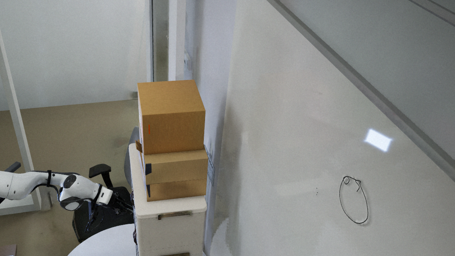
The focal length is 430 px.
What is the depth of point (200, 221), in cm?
181.1
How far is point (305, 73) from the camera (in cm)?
116.8
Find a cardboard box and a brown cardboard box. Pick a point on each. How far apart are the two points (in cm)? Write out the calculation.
Cardboard box: pixel (177, 119), depth ≈ 162.3 cm
Brown cardboard box: pixel (185, 162), depth ≈ 169.2 cm
Difference across the image ≈ 17.0 cm
Depth difference = 169.2 - 162.3 = 6.9 cm
Total distance = √(difference across the image² + depth difference²) = √(17.0² + 6.9²) = 18.3 cm
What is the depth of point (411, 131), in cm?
79.5
